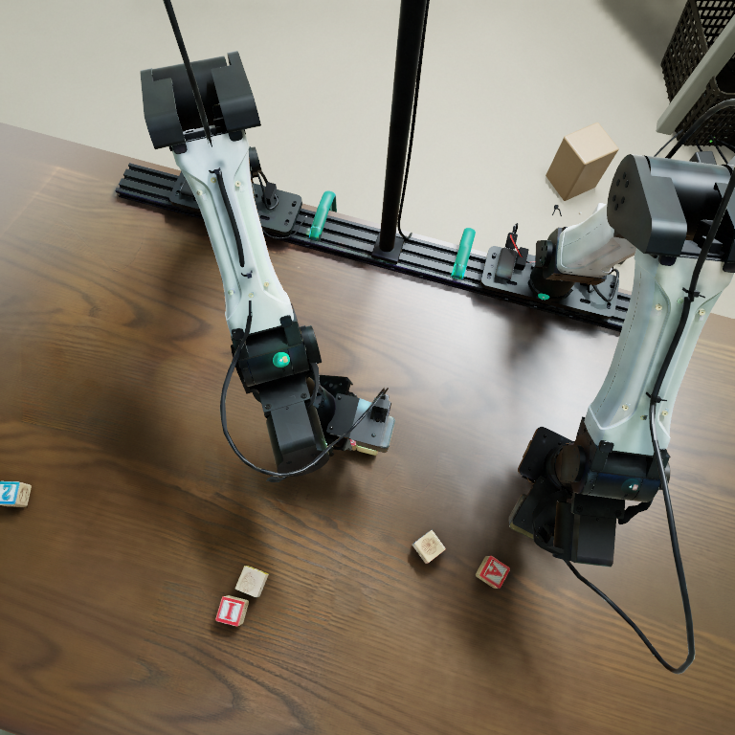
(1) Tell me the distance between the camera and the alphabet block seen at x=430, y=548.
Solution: Around 30.1in
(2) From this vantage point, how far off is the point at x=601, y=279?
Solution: Around 29.4in
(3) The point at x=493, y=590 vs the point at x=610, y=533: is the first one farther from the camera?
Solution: Yes
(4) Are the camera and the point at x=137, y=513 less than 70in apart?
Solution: Yes
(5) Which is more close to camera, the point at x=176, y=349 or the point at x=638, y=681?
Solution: The point at x=638, y=681
